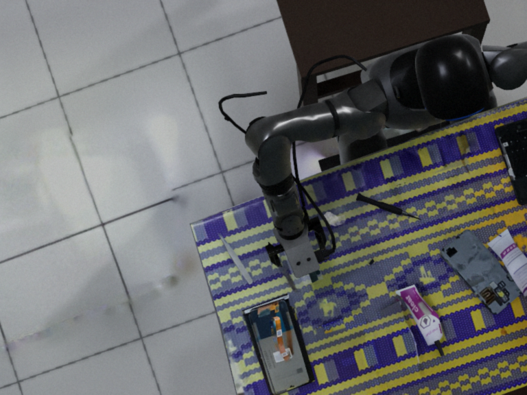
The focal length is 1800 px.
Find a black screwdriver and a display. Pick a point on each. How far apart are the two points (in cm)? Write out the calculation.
Black screwdriver: at (375, 202), depth ~ 345.4 cm
Display: at (290, 358), depth ~ 342.6 cm
Difference across the image ~ 33.9 cm
Depth difference = 345.4 - 342.6 = 2.8 cm
Straight-line distance = sqrt(difference across the image**2 + depth difference**2) = sqrt(33.9**2 + 2.8**2) = 34.0 cm
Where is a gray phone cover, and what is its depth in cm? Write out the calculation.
Location: (465, 255)
Edge pixels: (453, 240), (509, 303)
Size in pixels = sqrt((509 - 453)**2 + (303 - 240)**2) = 84 px
Physical size ~ 16.1 cm
Distance = focal length * physical size / size in pixels = 1800 * 16.1 / 84 = 345.0 cm
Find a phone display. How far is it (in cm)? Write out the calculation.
Location: (251, 330)
Edge pixels: (256, 353), (302, 337)
Size in pixels = sqrt((302 - 256)**2 + (353 - 337)**2) = 49 px
Physical size ~ 9.4 cm
Distance = focal length * physical size / size in pixels = 1800 * 9.4 / 49 = 345.3 cm
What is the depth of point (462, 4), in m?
3.840
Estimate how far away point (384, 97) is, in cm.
315.9
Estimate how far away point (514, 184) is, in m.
3.441
